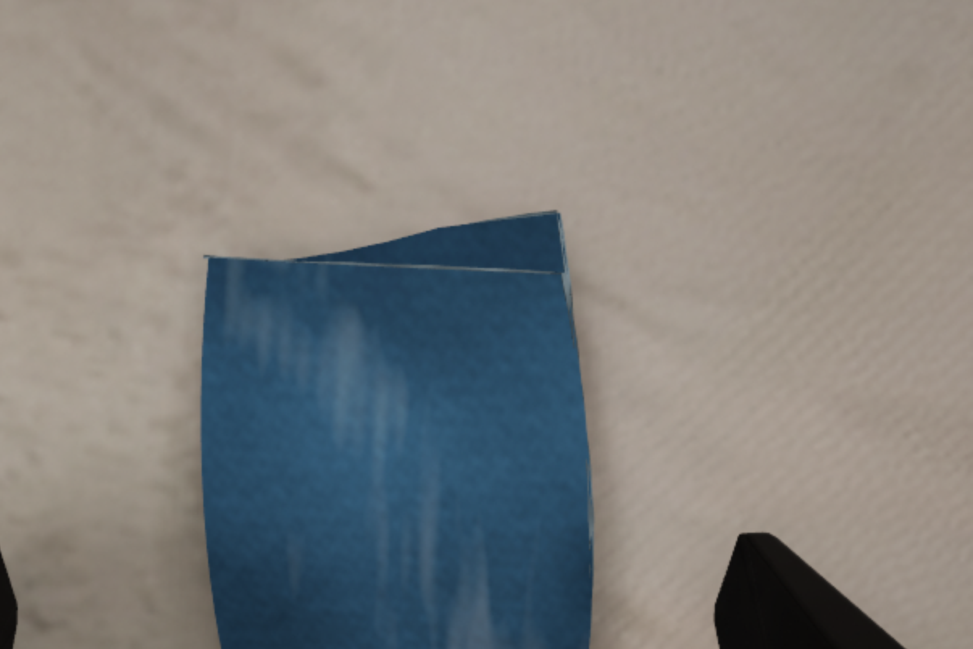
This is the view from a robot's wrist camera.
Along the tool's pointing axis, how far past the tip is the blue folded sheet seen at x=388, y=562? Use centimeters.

~2.2 centimeters

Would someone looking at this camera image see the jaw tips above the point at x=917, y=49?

No

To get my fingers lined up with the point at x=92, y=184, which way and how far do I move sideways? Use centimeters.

Left 3.8 centimeters

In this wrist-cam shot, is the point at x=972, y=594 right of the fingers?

Yes

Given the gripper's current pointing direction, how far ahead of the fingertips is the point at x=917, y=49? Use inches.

~2.5 inches

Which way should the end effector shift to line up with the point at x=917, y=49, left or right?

Right

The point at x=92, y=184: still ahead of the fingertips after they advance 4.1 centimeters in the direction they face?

Yes

